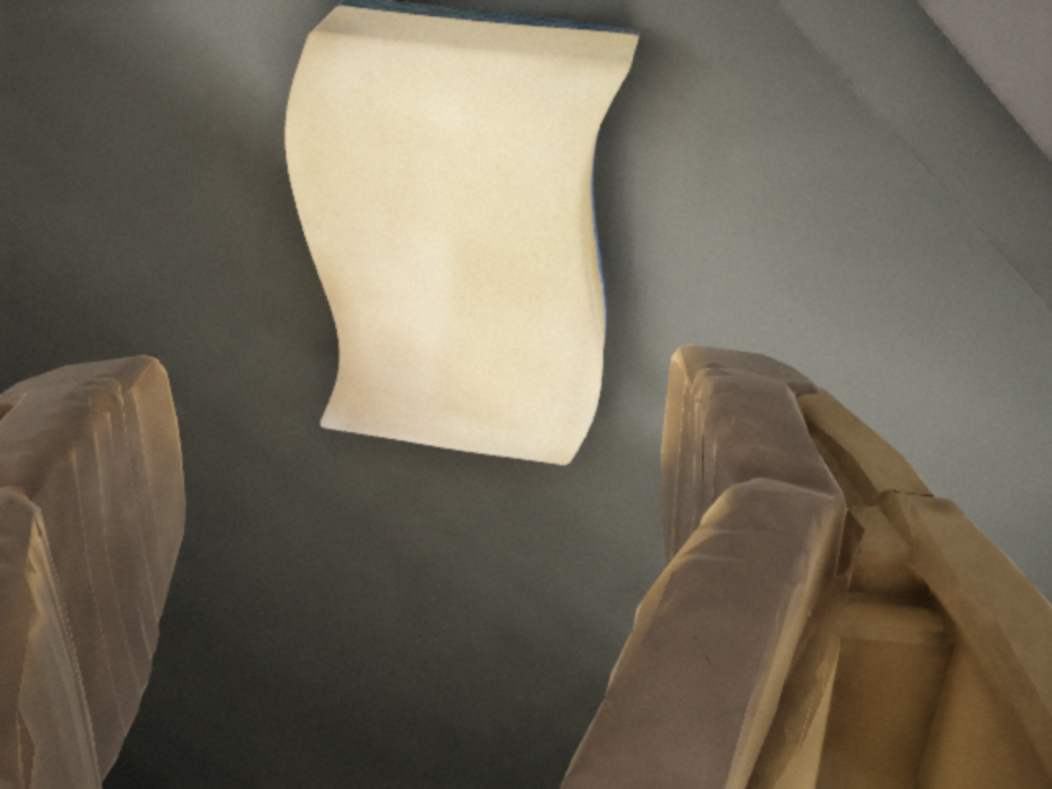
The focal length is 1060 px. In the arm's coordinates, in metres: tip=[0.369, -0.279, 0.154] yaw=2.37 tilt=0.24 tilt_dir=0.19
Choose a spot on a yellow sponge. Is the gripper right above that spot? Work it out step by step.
Yellow sponge: at (489, 219)
Going straight down, the gripper lands at: (540, 119)
Offset right in the image ≈ -0.012 m
Offset up in the image ≈ -0.025 m
Image right, in the arm's axes = (cos(yaw), sin(yaw)) = (cos(2.37), sin(2.37)) = (-0.717, 0.697)
Image up, in the arm's axes = (-sin(yaw), cos(yaw)) = (-0.697, -0.717)
Move = offset right × image right + offset up × image up = -0.012 × (-0.717, 0.697) + (-0.025) × (-0.697, -0.717) = (0.026, 0.010) m
Goal = tip + move = (0.369, -0.279) + (0.026, 0.010) = (0.395, -0.269) m
Distance to move = √(0.026² + 0.010²) = 0.028 m
Lined up (within 0.02 m)? 0.028 ≥ 0.02, so no
